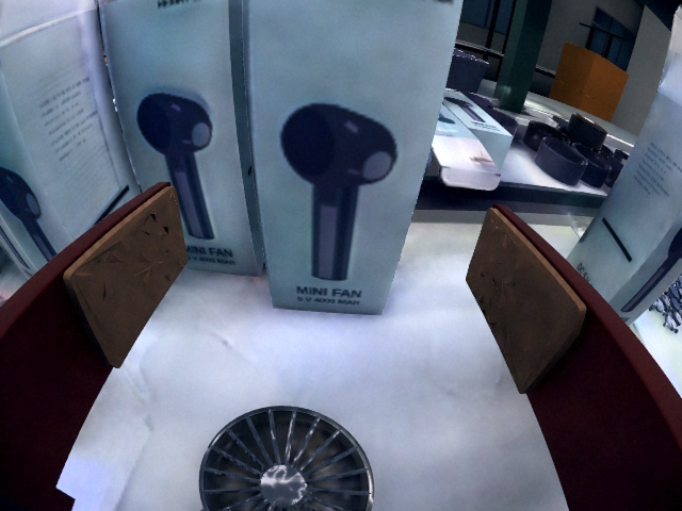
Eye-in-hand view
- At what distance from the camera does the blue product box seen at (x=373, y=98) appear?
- approx. 0.094 m
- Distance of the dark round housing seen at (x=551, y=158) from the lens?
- approx. 0.378 m
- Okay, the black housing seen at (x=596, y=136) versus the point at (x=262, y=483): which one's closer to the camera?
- the point at (x=262, y=483)
